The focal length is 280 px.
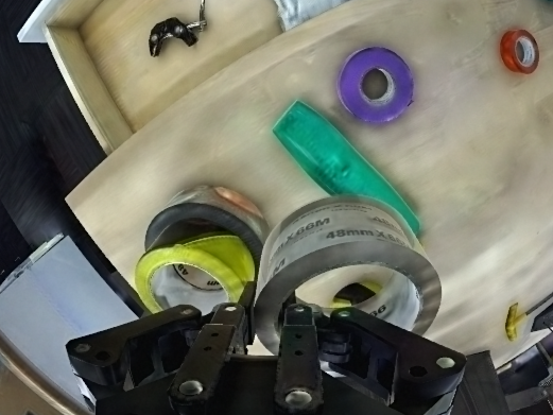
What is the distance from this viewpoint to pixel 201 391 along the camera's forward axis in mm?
56

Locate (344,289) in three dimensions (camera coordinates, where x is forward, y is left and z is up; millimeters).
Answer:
(351, -87, -106)

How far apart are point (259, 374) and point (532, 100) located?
396mm

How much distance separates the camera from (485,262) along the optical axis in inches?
13.08

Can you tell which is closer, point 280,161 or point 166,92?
point 280,161

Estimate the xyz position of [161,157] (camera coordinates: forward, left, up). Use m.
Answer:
(0.294, 0.127, 0.054)

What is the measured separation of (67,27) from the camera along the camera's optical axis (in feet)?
1.080

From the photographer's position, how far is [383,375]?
0.089m

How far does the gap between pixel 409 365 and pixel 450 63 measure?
289 mm

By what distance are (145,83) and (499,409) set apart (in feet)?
2.788

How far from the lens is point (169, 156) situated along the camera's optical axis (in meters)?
0.293

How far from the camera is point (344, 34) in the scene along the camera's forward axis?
22.9 centimetres

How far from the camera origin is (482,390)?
13.76 inches

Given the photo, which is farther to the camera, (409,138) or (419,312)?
(409,138)

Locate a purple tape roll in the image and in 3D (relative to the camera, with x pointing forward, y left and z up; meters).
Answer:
(353, 92), at (0.235, -0.069, 0.103)

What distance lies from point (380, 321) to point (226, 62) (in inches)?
15.77

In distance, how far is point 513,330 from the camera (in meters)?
0.391

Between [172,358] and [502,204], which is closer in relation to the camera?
[172,358]
